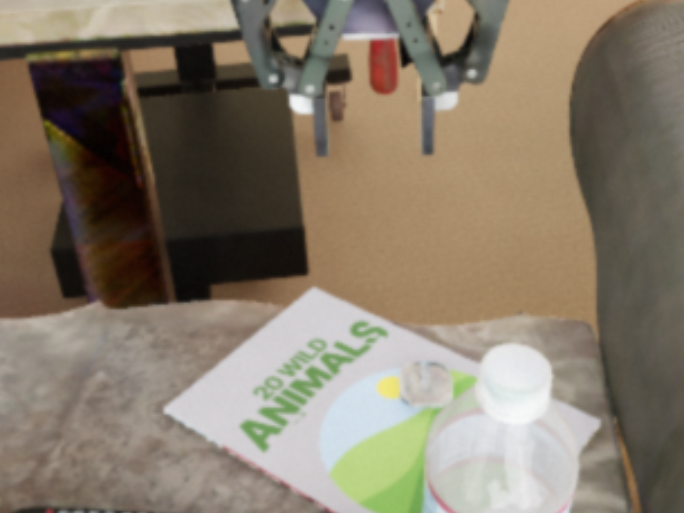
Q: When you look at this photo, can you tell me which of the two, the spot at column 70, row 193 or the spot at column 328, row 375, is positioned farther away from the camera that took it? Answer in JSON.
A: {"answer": "spot at column 70, row 193"}
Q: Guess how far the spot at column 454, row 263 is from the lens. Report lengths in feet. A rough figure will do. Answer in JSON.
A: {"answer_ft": 6}
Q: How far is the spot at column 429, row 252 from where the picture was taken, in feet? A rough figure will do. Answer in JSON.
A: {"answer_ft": 6}
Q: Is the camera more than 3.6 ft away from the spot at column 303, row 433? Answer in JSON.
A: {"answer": false}
